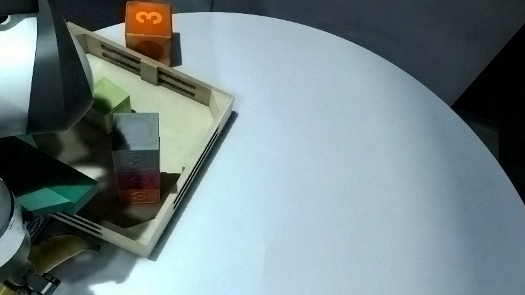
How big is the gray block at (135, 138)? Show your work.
True span ≈ 7.5 cm
Endpoints: (135, 112), (135, 171)
Apparent span = 171 - 112 = 59 px
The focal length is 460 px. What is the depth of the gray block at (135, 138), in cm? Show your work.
Distance from the camera = focal length · true span / apparent span = 460 · 7.5 / 59 = 58.5 cm
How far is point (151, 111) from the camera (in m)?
0.763
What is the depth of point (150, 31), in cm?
75.4
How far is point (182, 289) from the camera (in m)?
0.630
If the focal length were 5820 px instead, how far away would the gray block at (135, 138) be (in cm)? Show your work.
Distance from the camera = focal length · true span / apparent span = 5820 · 7.5 / 59 = 739.8 cm
